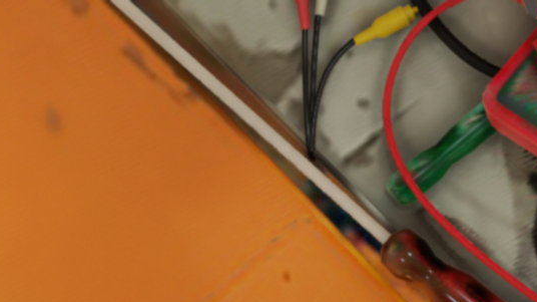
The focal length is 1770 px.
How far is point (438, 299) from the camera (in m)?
0.851
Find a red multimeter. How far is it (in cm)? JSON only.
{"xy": [532, 101], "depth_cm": 82.8}
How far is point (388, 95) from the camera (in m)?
0.871
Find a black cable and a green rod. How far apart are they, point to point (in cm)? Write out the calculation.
Black cable: pixel (461, 47), depth ≈ 86.7 cm
Green rod: pixel (431, 159), depth ≈ 85.8 cm
Gap in the image plane ≈ 5.7 cm
Depth gap = 86.7 - 85.8 = 0.9 cm
Straight-line distance = √(gap in the image plane² + depth gap²) = √(5.7² + 0.9²) = 5.8 cm
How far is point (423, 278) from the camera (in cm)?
85.3
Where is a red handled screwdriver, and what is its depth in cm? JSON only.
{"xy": [406, 253], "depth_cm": 85.1}
